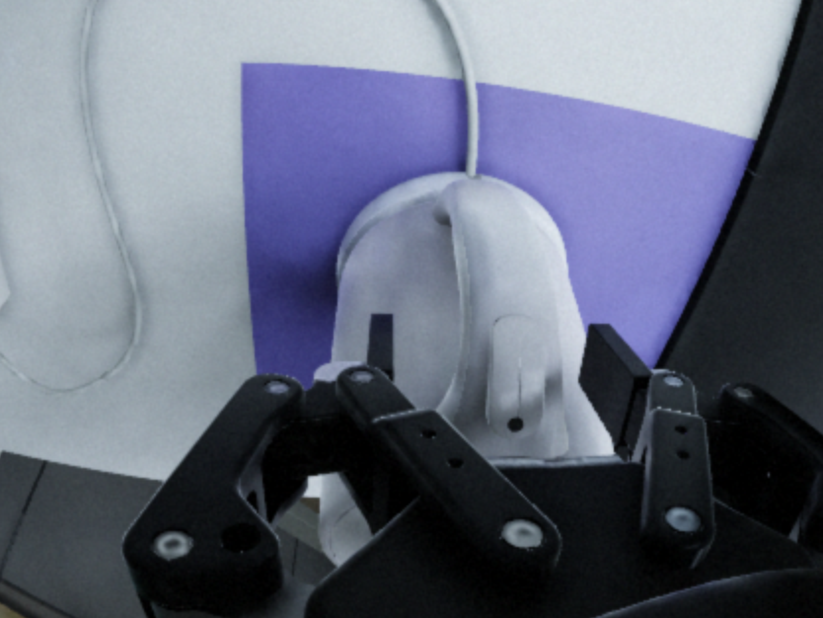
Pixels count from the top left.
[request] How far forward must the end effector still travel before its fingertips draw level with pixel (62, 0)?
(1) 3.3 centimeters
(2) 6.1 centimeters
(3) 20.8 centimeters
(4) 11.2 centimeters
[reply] 4
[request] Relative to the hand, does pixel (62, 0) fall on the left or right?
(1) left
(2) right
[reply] 1
